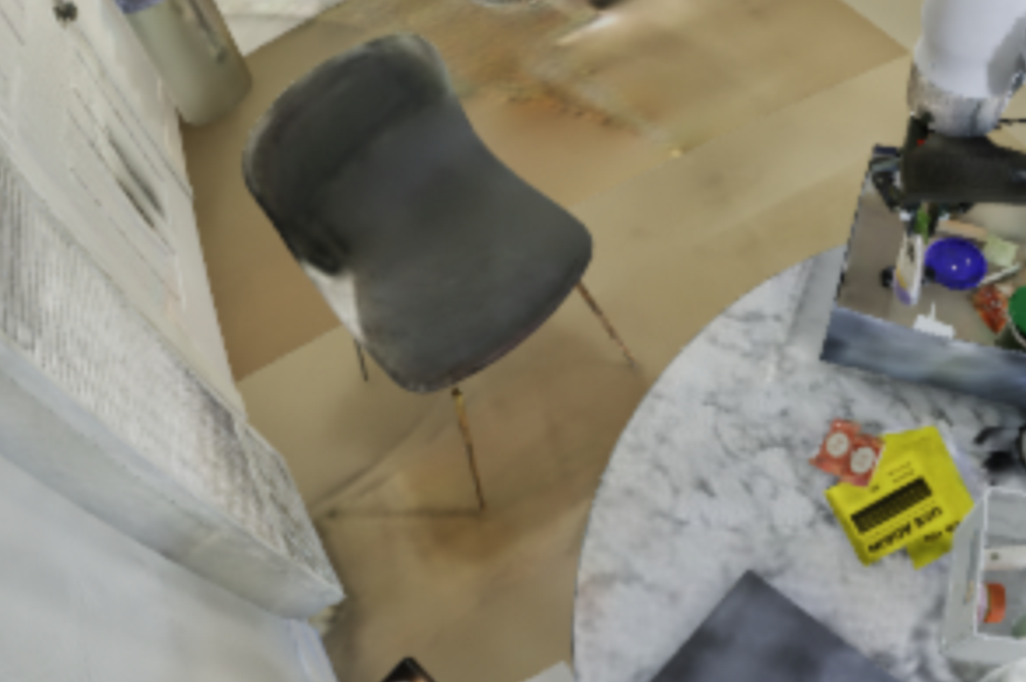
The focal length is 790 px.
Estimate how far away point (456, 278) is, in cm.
138.3
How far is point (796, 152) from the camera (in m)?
2.125
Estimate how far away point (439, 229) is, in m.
1.468
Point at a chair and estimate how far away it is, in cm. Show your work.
Location: (435, 264)
Edges: (329, 306), (528, 183)
Apparent size = sqrt((528 - 329)^2 + (306 - 183)^2) = 234 px
Physical size: about 44.4 cm
Depth = focal length * physical size / apparent size = 790 * 44.4 / 234 = 149.9 cm
